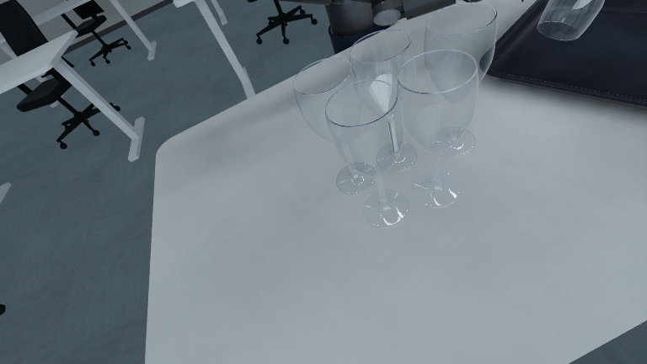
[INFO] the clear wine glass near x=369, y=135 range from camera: 0.265 m
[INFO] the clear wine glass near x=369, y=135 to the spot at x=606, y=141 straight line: 0.360 m
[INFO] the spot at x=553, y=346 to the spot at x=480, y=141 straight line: 0.279 m
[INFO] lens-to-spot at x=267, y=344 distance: 0.355 m
